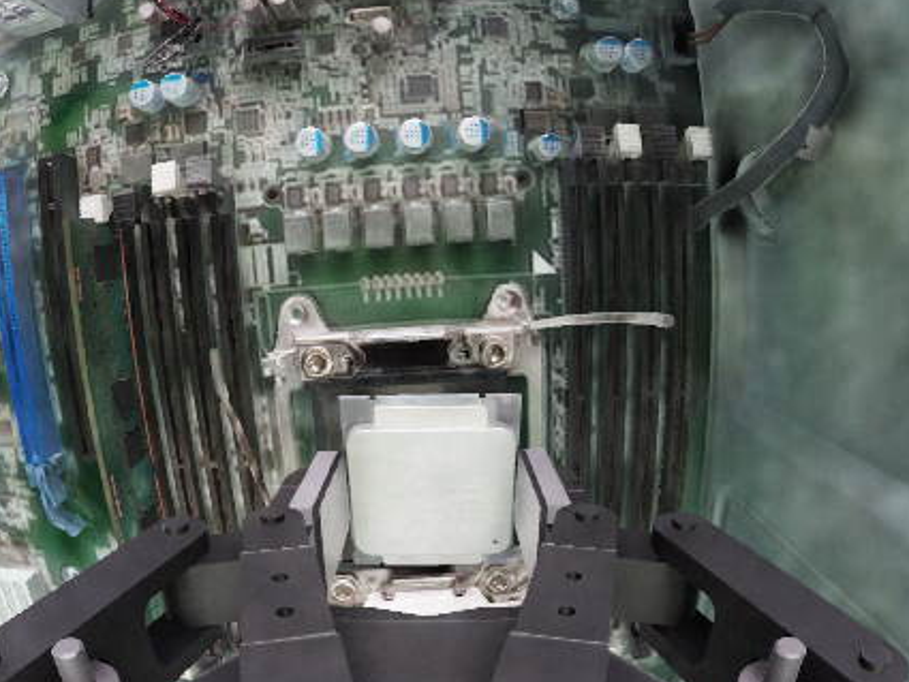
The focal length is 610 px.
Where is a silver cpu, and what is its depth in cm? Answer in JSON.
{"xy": [439, 454], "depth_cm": 14.8}
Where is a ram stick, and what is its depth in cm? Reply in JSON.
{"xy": [112, 321], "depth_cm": 14.6}
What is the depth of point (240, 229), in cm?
15.6
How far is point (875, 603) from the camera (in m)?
0.090
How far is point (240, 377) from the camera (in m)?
0.161
